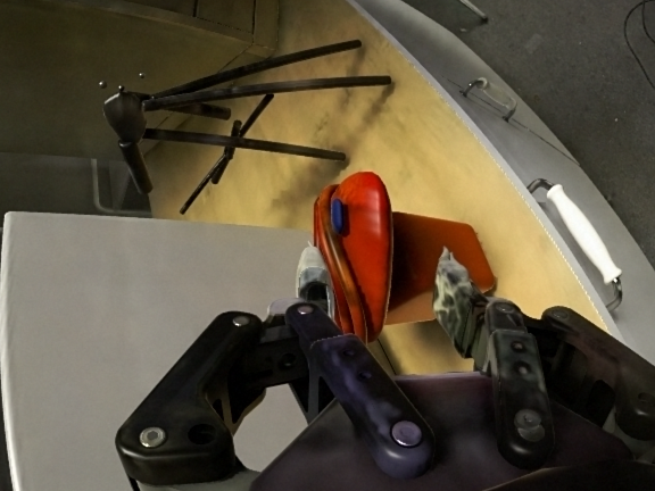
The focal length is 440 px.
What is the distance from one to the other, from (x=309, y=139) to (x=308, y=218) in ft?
0.307

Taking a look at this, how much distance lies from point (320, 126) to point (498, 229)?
9.85 inches

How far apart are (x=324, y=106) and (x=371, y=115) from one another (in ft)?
0.258

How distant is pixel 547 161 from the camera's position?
25.05 inches

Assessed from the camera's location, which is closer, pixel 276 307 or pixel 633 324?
pixel 276 307

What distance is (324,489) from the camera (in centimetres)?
6.8

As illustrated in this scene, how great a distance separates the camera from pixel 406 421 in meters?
0.075

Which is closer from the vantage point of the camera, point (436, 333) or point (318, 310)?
point (318, 310)

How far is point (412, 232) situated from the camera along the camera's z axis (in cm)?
26.6

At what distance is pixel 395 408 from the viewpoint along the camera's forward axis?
7.8 cm

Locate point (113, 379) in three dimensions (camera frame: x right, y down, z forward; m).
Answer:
(-0.120, 0.074, 0.217)

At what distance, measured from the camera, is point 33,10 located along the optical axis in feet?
1.236

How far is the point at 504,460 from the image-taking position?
0.235 ft

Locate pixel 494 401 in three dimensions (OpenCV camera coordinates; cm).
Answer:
(3.8, 3.4, 8.8)

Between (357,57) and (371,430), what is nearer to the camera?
(371,430)

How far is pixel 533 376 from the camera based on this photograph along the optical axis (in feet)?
0.287

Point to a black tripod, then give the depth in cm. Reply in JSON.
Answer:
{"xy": [123, 122], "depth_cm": 31.1}

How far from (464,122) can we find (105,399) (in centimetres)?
32.8
